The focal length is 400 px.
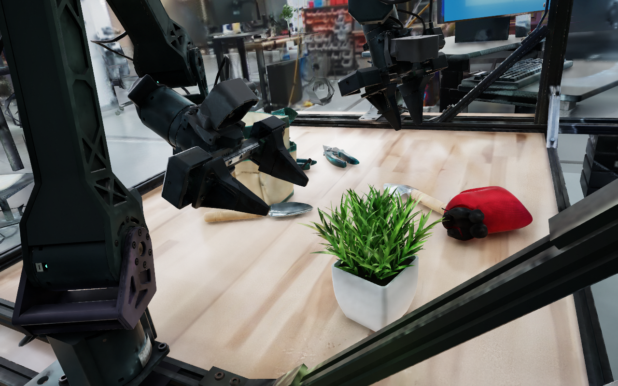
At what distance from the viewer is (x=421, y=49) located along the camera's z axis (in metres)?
0.559

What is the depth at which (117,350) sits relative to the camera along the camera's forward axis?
0.310 metres

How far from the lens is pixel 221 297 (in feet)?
1.591

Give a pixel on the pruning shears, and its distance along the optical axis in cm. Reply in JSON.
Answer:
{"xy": [338, 162], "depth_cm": 83.4}

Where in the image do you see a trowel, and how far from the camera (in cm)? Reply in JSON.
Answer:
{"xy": [283, 211], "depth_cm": 67.5}

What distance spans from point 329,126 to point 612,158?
0.667 meters

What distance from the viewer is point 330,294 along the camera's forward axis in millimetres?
471

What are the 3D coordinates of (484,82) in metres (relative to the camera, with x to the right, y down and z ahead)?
(0.403, -0.254, 0.932)

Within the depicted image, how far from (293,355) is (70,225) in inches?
9.03

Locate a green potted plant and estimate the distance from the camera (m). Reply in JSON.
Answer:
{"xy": [357, 277], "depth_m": 0.385}

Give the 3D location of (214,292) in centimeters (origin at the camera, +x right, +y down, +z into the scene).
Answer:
(-11.6, 12.2, 49.6)

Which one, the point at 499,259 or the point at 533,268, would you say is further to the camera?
the point at 499,259

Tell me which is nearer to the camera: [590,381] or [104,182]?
[104,182]

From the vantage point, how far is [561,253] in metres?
0.167

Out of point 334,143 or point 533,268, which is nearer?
point 533,268

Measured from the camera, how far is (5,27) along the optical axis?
26.9 cm

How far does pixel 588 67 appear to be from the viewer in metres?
1.326

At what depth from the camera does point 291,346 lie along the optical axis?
40.3 cm

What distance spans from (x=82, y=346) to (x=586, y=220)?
321mm

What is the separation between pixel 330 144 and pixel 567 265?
839 millimetres
